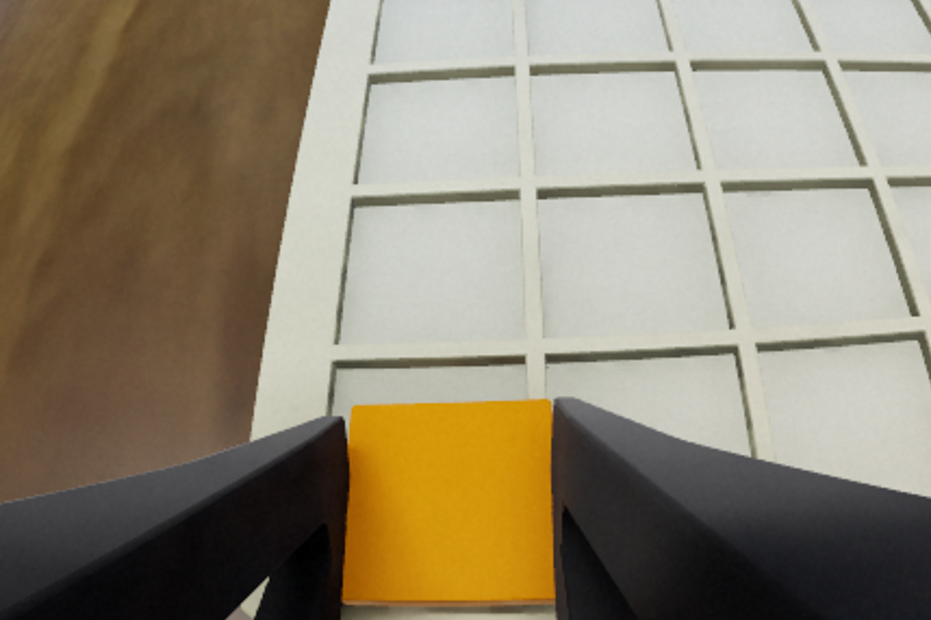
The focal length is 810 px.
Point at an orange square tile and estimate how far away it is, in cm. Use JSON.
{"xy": [428, 527], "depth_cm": 9.2}
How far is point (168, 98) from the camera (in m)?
0.156
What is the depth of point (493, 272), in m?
0.122
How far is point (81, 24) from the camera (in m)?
0.176
